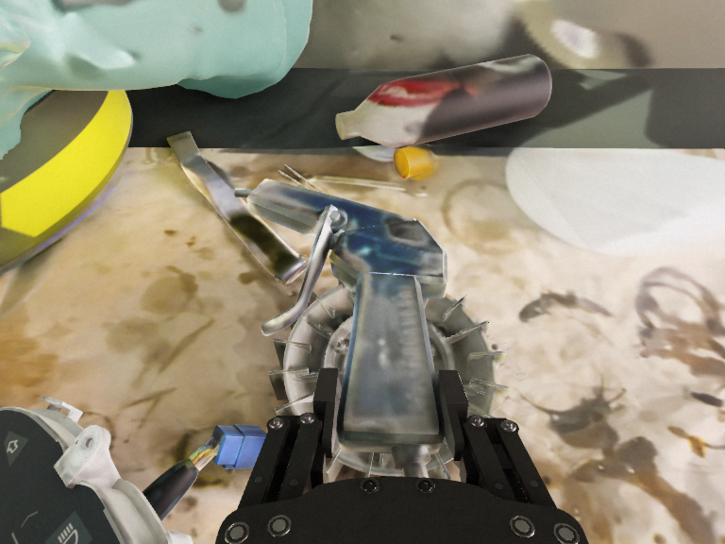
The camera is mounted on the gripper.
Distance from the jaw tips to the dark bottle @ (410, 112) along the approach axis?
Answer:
298 millimetres
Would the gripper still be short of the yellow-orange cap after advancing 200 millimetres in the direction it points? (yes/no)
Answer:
yes
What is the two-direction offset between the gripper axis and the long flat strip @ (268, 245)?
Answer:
91 millimetres left, 22 millimetres down
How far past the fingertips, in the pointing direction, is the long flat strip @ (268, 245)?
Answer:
210 millimetres
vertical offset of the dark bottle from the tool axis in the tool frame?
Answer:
74 millimetres up
